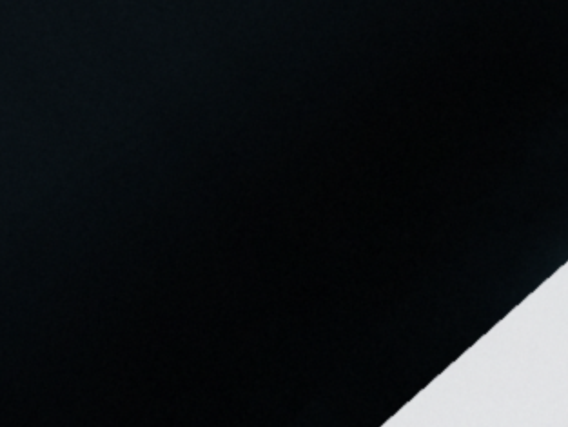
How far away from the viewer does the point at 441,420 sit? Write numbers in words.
Sixty-six centimetres

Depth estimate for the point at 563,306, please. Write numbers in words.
Sixty-nine centimetres

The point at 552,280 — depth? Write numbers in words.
Seventy-five centimetres

